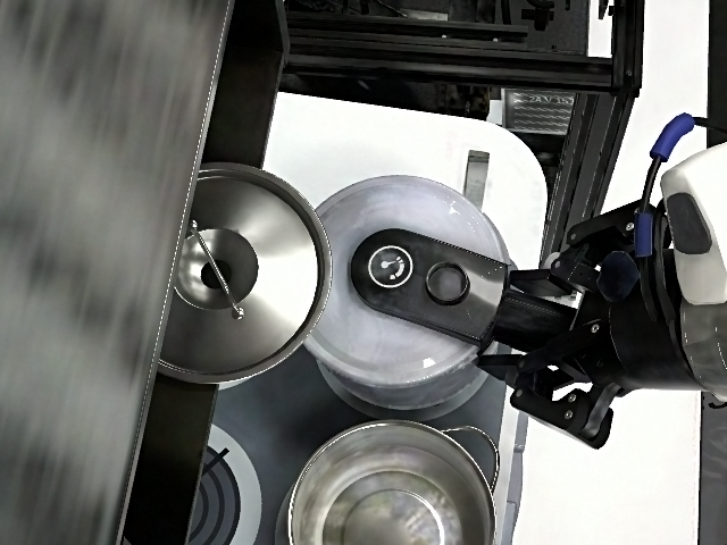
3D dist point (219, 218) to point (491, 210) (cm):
27.8
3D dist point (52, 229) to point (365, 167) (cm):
43.3
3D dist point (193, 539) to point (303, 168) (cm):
25.3
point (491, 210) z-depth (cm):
108.6
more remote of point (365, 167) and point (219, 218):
point (365, 167)
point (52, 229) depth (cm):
69.0
